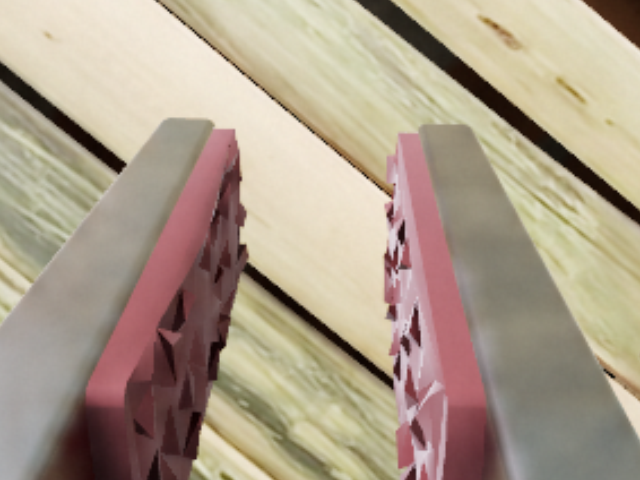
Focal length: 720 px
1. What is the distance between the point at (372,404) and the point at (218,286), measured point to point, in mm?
111 millimetres
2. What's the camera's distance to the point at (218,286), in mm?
60 millimetres
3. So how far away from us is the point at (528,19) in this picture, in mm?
147 millimetres
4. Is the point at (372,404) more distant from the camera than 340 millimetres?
No
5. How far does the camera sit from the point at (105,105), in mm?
149 millimetres
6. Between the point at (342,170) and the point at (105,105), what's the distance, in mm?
52 millimetres
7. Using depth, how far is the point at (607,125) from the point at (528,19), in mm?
28 millimetres
